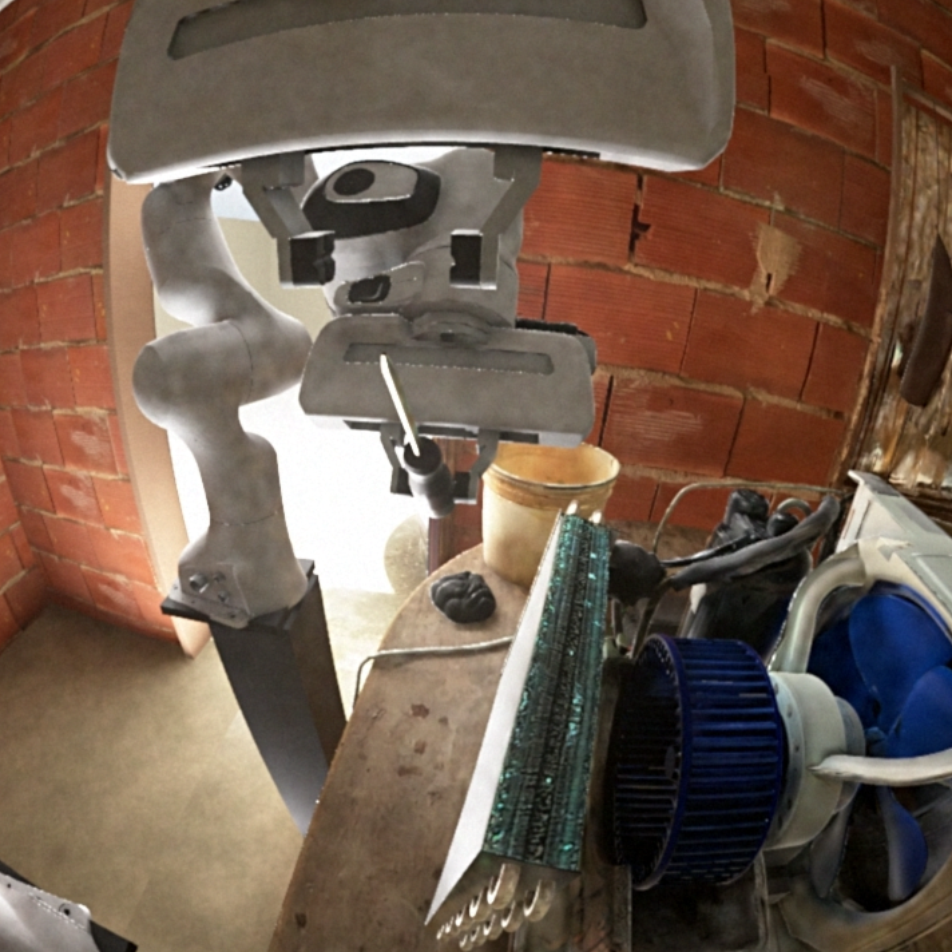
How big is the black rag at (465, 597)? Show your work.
True span: about 8.7 cm
Edges: (433, 605), (492, 592)
Apparent span = sqrt((492 - 433)^2 + (605 - 592)^2) = 60 px
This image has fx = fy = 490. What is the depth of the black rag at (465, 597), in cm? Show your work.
Distance = focal length * true span / apparent span = 490 * 8.7 / 60 = 71.0 cm
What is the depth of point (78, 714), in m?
1.097
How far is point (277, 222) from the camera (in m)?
0.128
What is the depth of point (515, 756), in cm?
19.6
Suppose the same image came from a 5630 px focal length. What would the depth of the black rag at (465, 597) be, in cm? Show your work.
Distance = focal length * true span / apparent span = 5630 * 8.7 / 60 = 816.3 cm
